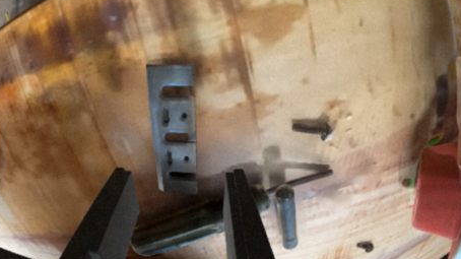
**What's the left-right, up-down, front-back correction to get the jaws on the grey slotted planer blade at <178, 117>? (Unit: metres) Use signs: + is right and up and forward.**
(-0.004, 0.015, 0.046)

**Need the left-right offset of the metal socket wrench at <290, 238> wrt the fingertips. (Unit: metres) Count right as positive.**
0.077

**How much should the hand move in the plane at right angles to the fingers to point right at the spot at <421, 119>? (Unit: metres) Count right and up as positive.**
(0.196, 0.010)

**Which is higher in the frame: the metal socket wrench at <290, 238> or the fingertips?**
the fingertips

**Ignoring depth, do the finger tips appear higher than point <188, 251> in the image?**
yes

